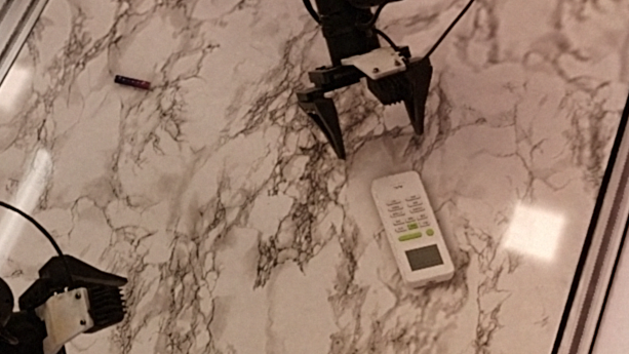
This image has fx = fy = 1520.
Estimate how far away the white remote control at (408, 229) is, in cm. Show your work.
Physical span ≈ 5.7 cm
Endpoints: (388, 237), (435, 220)
Apparent span = sqrt((435 - 388)^2 + (237 - 220)^2) = 50 px
Depth = focal length * physical span / apparent span = 1520 * 5.7 / 50 = 173.3 cm
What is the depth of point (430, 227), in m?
1.67
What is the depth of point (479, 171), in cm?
172.3
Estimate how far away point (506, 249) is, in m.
1.67
